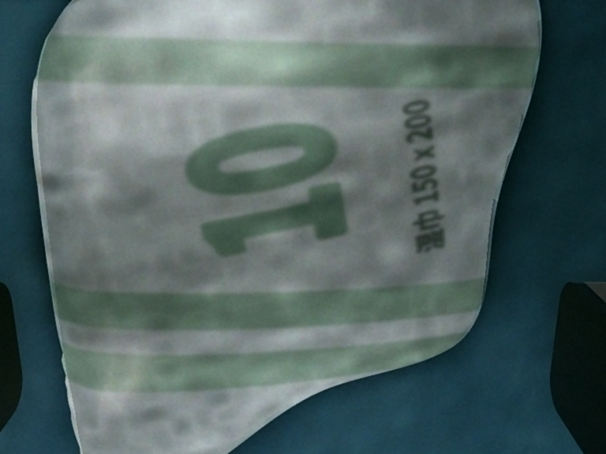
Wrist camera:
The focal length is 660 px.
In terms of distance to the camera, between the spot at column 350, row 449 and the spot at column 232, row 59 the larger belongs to the spot at column 350, row 449.
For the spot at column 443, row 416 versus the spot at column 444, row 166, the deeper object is the spot at column 443, row 416.
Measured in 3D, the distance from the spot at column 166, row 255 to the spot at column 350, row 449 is 6 cm.
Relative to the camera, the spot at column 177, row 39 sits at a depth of 10 cm.
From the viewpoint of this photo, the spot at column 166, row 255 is 11 cm away.
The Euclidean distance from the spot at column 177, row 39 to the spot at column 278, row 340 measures 6 cm.
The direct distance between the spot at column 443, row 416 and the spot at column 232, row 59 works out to 9 cm.
